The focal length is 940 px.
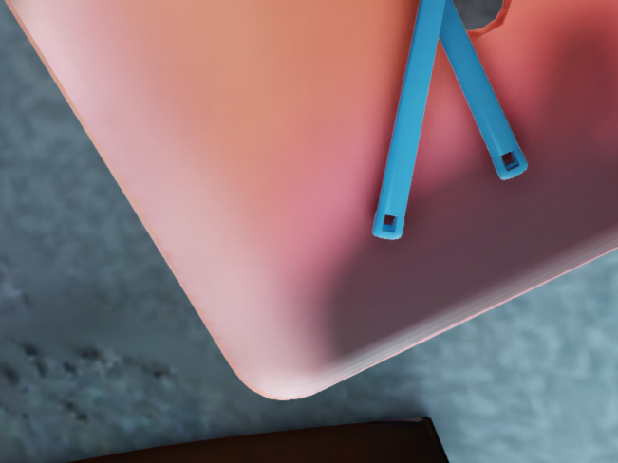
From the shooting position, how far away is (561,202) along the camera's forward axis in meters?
0.284

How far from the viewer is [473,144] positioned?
0.277 meters

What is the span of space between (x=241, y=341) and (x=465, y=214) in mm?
78

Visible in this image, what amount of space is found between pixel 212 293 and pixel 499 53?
110 mm

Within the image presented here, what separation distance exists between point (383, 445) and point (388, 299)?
0.355 metres

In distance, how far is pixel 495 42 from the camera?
0.268m

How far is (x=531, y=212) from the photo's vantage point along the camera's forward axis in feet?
0.932

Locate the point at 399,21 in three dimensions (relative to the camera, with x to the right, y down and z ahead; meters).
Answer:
(0.025, -0.059, 0.264)

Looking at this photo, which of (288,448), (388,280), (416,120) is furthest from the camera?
(288,448)

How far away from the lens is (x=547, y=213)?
0.933 feet

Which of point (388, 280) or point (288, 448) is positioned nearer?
point (388, 280)

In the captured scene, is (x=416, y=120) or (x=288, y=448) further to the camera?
(x=288, y=448)

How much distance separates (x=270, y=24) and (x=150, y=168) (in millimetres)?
54

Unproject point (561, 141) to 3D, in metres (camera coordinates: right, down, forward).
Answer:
(0.073, -0.026, 0.278)

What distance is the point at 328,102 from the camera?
0.271 m

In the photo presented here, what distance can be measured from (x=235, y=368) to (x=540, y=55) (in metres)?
0.132

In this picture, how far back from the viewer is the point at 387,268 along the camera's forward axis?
288 mm

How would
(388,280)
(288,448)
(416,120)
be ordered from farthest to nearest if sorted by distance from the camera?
1. (288,448)
2. (388,280)
3. (416,120)

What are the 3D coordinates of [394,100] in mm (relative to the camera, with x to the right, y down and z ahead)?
(24, -38, 271)

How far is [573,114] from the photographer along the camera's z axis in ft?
0.903

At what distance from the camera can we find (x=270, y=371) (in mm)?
297
